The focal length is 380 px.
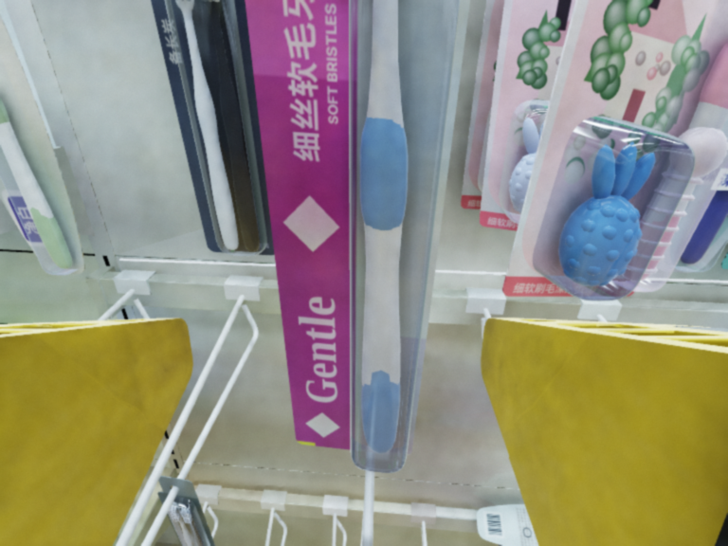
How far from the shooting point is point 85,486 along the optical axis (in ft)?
0.194

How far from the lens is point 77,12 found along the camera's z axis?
270mm

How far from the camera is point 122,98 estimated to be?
11.61 inches

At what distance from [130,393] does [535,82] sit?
21.1cm

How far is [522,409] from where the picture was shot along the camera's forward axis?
0.231 feet

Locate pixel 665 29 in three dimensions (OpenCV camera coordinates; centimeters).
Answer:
(9.2, -7.4, 11.7)

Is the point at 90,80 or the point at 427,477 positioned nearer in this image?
the point at 90,80

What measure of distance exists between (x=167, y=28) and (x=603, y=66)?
9.19 inches

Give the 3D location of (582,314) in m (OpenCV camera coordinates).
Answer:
(0.186, 0.035, 0.327)

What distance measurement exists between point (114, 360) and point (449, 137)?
8.1 cm

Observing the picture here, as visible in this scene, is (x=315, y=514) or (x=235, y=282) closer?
(x=235, y=282)

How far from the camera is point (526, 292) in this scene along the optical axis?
0.162 metres

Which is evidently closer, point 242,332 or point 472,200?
point 472,200

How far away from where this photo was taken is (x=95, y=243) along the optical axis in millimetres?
358

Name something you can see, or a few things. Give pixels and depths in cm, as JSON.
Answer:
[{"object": "magenta toothbrush pack", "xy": [358, 339], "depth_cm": 10.6}]

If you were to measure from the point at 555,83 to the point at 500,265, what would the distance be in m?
0.235

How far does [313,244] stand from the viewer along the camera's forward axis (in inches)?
4.19

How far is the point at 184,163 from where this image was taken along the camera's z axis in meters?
0.316
